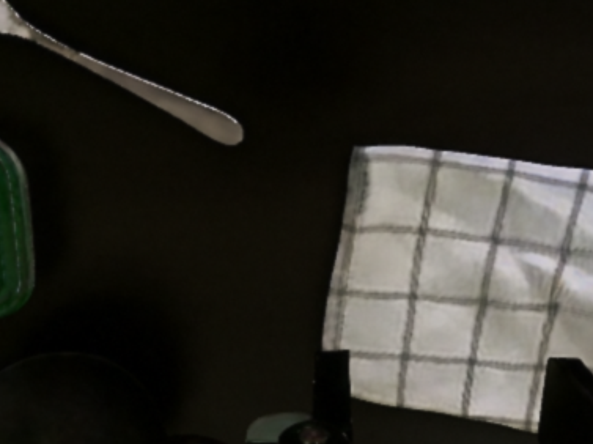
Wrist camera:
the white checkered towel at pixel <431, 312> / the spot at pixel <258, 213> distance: 10.7 cm.
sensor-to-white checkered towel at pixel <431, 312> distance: 39.1 cm.
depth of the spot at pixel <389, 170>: 37.2 cm.
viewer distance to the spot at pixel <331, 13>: 35.7 cm.
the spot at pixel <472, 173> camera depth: 37.3 cm.
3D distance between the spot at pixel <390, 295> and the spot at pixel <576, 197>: 10.7 cm.
